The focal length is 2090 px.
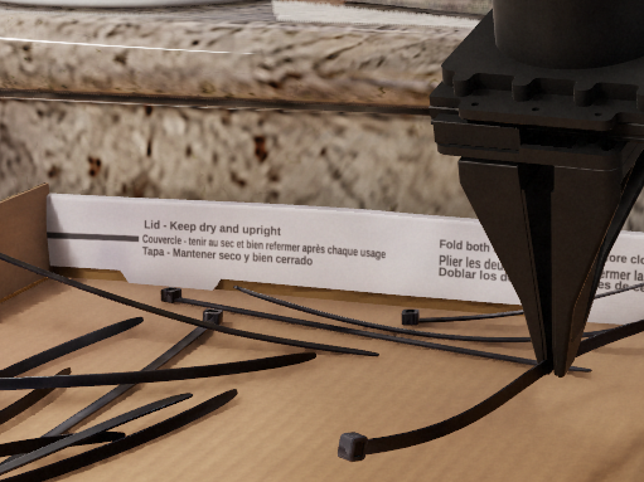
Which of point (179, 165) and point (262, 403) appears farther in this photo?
point (179, 165)

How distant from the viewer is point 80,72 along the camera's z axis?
910 mm

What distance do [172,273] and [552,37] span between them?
0.975 ft

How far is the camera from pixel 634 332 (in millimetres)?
735

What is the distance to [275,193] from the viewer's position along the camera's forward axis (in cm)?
91.2

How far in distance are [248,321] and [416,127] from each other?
0.368ft

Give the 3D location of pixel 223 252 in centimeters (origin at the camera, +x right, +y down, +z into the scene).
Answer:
(-4.2, 0.5, 90.0)

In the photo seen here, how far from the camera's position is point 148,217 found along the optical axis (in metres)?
0.909

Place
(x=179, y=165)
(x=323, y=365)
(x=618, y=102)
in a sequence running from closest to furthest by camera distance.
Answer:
(x=618, y=102), (x=323, y=365), (x=179, y=165)

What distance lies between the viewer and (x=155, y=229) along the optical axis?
0.909 meters

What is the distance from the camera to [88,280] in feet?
3.023

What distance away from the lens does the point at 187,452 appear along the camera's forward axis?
691 mm

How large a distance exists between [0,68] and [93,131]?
4.9 cm

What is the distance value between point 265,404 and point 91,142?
0.742ft

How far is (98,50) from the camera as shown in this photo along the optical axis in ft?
2.970

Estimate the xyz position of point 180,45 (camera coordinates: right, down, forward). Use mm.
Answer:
(-60, -84, 897)

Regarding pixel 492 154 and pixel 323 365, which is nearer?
pixel 492 154
